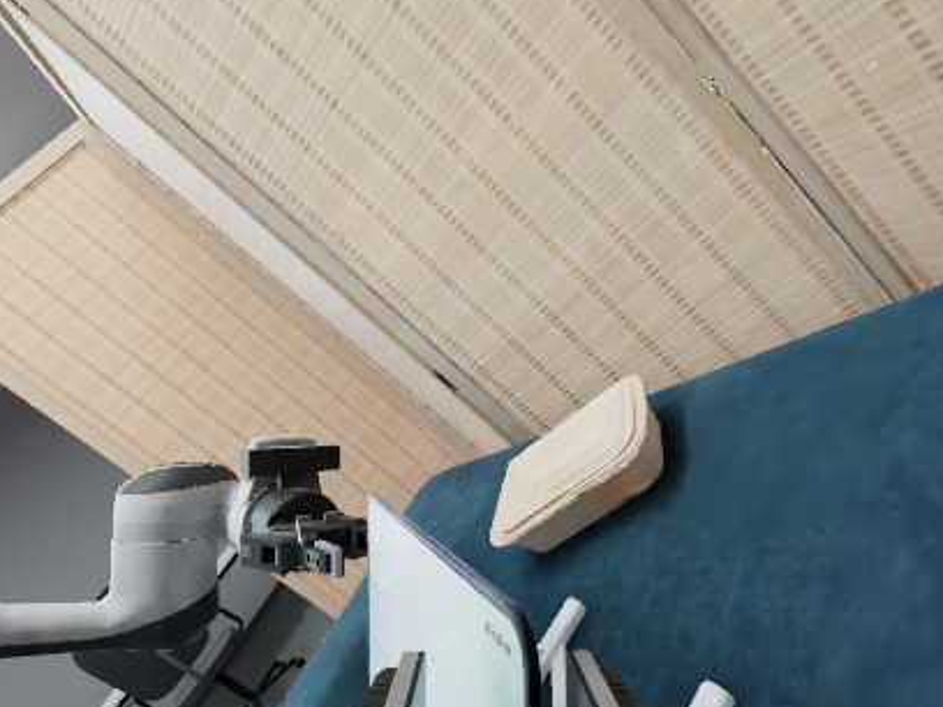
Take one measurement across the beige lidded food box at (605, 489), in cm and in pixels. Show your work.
Actual size ≈ 14.4 cm
Endpoints: (546, 551), (660, 433)
Size in pixels = √((660 - 546)² + (551 - 433)²) = 164 px
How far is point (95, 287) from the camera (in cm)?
107.7
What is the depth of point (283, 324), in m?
1.194
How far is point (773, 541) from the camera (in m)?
0.314
